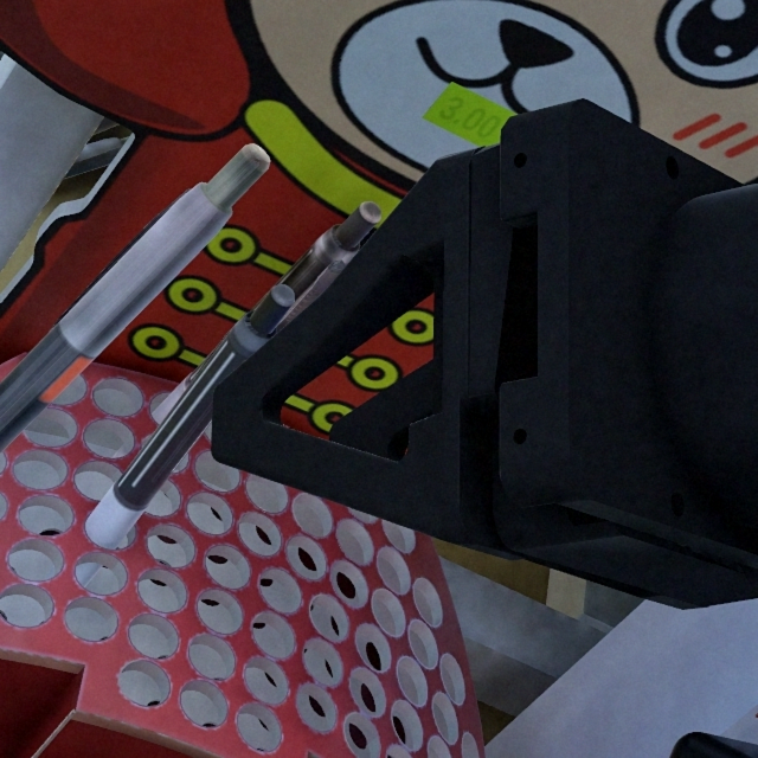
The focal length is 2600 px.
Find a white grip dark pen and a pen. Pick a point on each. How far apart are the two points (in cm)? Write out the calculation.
White grip dark pen: at (262, 329), depth ~ 62.1 cm
Pen: at (106, 313), depth ~ 50.7 cm
Gap in the image plane ~ 2.5 cm
Depth gap = 62.1 - 50.7 = 11.4 cm
Distance = sqrt(gap in the image plane**2 + depth gap**2) = sqrt(2.5**2 + 11.4**2) = 11.7 cm
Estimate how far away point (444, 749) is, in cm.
72.9
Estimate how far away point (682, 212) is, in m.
0.428
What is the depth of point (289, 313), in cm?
66.4
